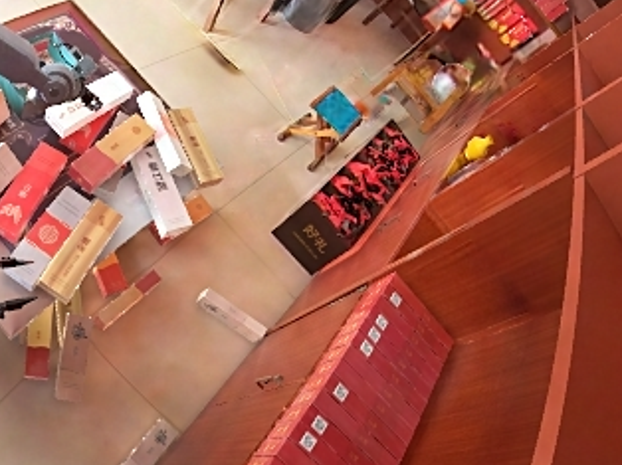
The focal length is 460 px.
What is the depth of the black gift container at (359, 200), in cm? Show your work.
True size ≈ 29.0 cm
Edge pixels: (329, 174), (374, 219)
Size in the image = √((374 − 329)² + (219 − 174)²) = 64 px
Distance = focal length × true size ÷ size in the image = 460 × 29.0 ÷ 64 = 208.4 cm
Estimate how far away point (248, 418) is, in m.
1.156
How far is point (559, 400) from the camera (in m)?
0.460
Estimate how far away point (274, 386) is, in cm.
122.6
